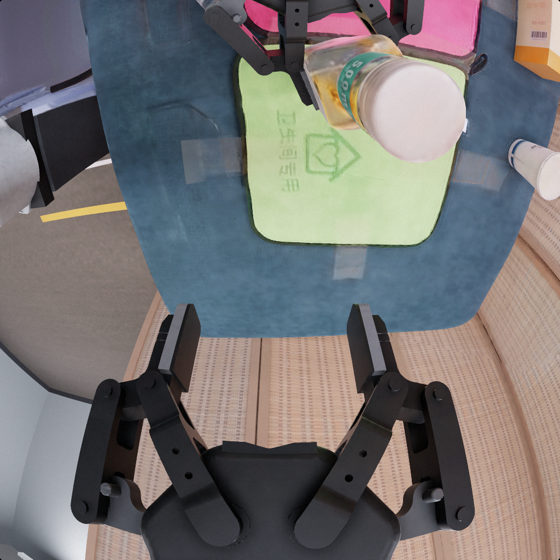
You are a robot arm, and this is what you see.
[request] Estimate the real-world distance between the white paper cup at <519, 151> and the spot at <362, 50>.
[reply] About 356 millimeters, straight-line.
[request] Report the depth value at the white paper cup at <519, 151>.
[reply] Looks like 257 millimeters.
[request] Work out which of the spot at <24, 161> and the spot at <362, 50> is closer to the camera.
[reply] The spot at <362, 50> is closer to the camera.
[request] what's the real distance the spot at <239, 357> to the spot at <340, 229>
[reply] Roughly 603 millimeters.
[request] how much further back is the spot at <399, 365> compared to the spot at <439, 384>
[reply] The spot at <399, 365> is farther by 841 millimeters.
